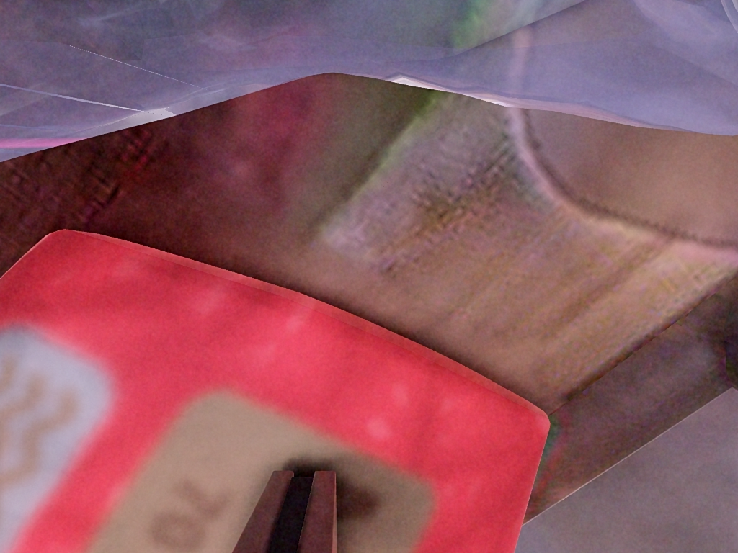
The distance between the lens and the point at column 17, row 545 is 6.5 centimeters.
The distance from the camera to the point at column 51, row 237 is 7.7 centimeters.
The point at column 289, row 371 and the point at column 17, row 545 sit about 6.2 centimeters from each other.
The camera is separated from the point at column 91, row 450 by 6.7 centimeters.
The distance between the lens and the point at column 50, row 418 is 6.7 centimeters.
